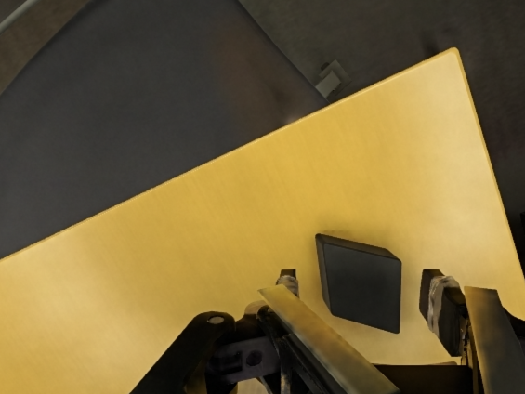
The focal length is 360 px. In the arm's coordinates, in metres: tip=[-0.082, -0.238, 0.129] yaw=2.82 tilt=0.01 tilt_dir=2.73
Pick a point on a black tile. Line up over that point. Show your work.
Black tile: at (372, 282)
Where the gripper would land: (347, 261)
Offset right in the image ≈ 0.015 m
Offset up in the image ≈ -0.012 m
Image right, in the arm's axes = (cos(yaw), sin(yaw)) = (cos(2.82), sin(2.82)) = (-0.949, 0.316)
Image up, in the arm's axes = (-sin(yaw), cos(yaw)) = (-0.316, -0.949)
Move = offset right × image right + offset up × image up = 0.015 × (-0.949, 0.316) + (-0.012) × (-0.316, -0.949) = (-0.010, 0.016) m
Target = tip + move = (-0.082, -0.238) + (-0.010, 0.016) = (-0.092, -0.222) m
Length of the move = √((-0.010)² + 0.016²) = 0.019 m
Lined up before moving (within 0.02 m)? 0.019 < 0.02, so yes
